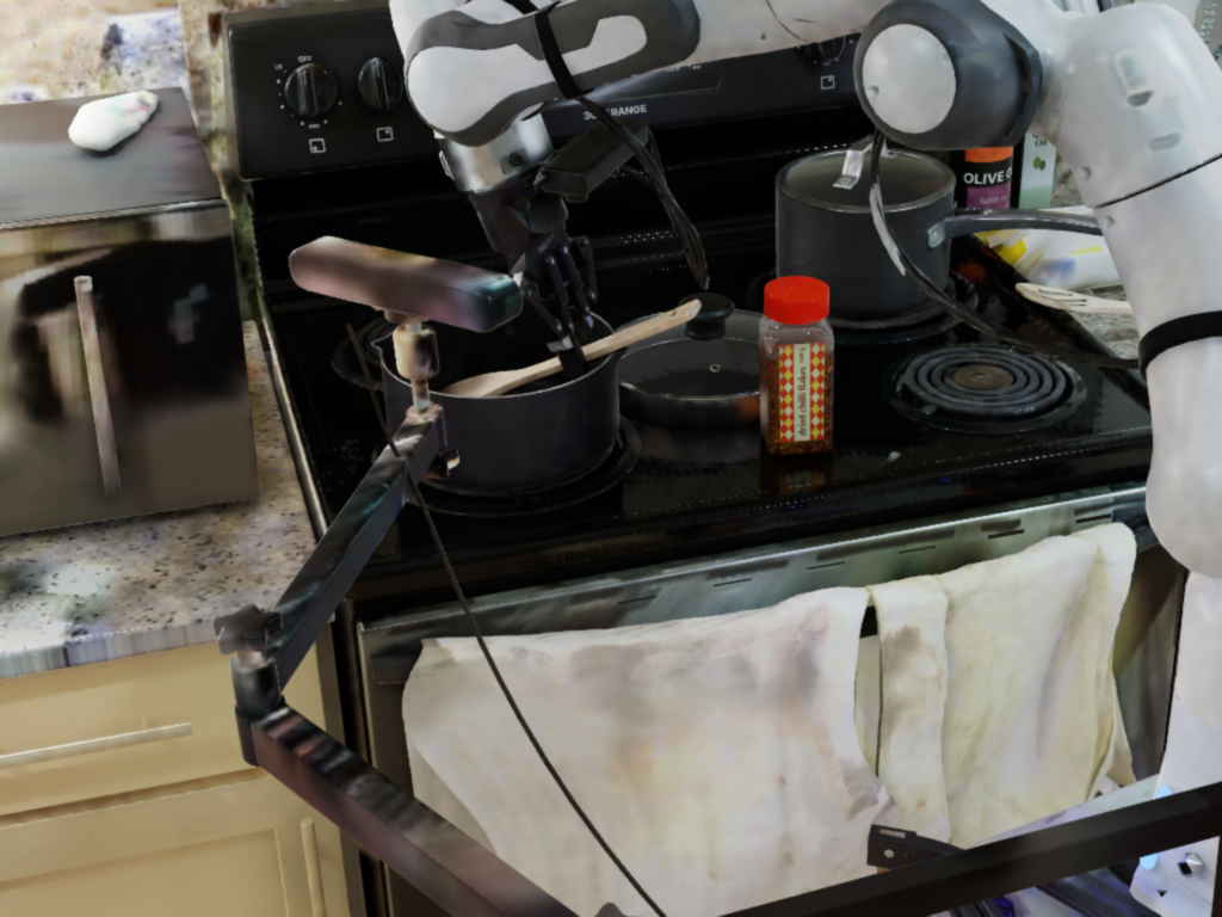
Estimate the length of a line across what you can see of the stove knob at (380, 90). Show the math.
Real size ≈ 5.3 cm
Endpoints: (380, 57), (380, 111)
Apparent size = 111 − 57 = 54 px
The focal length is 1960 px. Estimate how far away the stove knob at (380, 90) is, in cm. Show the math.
Depth = focal length × real size ÷ apparent size = 1960 × 5.3 ÷ 54 = 192.4 cm
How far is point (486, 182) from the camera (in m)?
1.588
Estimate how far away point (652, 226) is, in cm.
212.2
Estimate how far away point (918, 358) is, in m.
1.845
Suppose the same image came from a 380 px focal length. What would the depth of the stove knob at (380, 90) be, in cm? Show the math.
Depth = focal length × real size ÷ apparent size = 380 × 5.3 ÷ 54 = 37.3 cm
